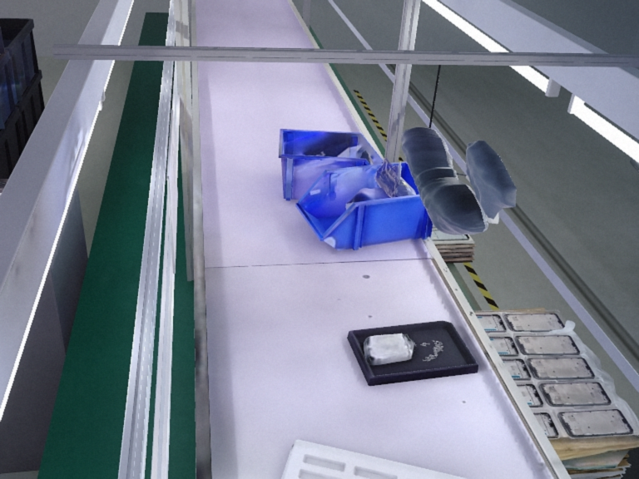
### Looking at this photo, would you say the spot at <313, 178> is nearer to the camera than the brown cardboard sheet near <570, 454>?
no

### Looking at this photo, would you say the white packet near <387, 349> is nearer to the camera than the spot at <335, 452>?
no

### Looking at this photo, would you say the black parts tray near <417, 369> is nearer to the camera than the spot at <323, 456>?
no

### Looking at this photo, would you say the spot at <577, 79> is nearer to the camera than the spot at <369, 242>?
yes

